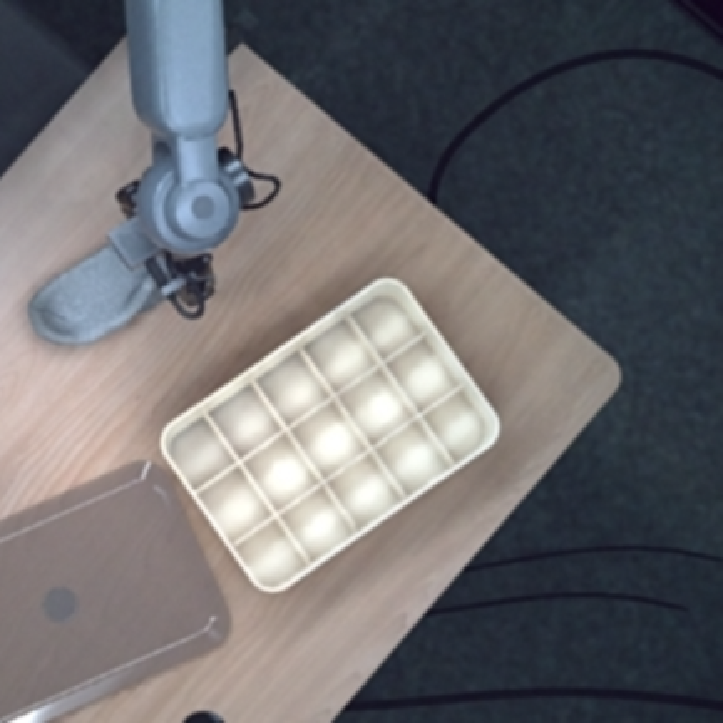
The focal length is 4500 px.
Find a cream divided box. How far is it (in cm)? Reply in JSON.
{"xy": [322, 424], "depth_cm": 442.5}
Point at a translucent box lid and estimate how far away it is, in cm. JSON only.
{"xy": [82, 623], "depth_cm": 440.9}
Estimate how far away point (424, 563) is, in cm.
441.4
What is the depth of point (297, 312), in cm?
444.2
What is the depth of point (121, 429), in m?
4.431
